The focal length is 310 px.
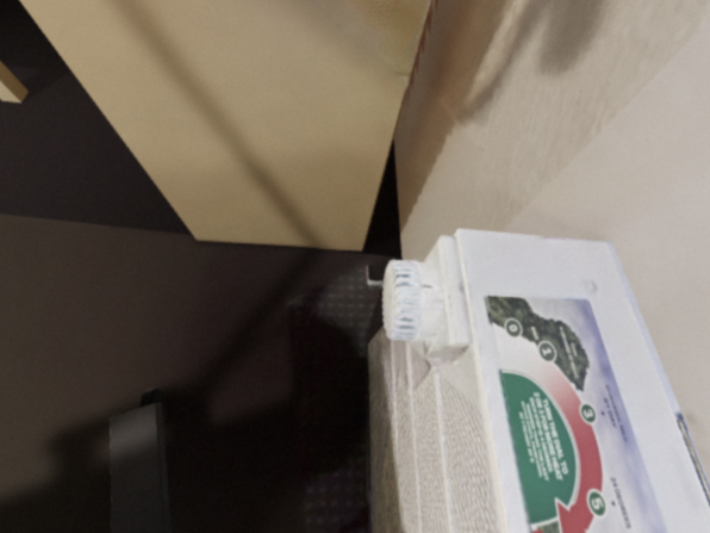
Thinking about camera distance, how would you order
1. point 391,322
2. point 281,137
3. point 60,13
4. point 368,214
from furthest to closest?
point 368,214
point 281,137
point 60,13
point 391,322

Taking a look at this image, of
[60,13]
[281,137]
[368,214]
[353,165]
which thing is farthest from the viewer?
[368,214]

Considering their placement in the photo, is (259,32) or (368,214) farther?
(368,214)

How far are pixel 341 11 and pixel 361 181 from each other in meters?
0.30

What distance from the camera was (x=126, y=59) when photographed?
40.7 centimetres

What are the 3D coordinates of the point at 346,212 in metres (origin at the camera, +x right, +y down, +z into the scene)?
(-0.019, -0.127, 0.721)

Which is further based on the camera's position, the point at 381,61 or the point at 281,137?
the point at 281,137

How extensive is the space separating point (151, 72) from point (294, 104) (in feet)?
0.62

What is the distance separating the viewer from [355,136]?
20.33 inches

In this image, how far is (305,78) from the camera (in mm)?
425

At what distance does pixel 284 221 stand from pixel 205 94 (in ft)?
1.11

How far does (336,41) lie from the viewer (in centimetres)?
38.1

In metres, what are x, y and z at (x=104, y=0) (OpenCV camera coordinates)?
(-0.279, -0.297, 0.349)

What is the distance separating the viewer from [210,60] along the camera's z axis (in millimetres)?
406

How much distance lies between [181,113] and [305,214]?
0.31m

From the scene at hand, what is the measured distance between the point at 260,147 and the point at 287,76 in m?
0.15

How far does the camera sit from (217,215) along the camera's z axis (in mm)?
735

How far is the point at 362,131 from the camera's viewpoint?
1.664 feet

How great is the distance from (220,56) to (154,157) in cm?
26.4

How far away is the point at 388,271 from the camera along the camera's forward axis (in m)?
0.23

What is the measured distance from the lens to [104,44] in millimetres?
391

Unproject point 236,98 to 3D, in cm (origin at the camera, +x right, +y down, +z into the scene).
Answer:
(-17.4, -24.8, 45.6)

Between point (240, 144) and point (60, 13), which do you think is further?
point (240, 144)
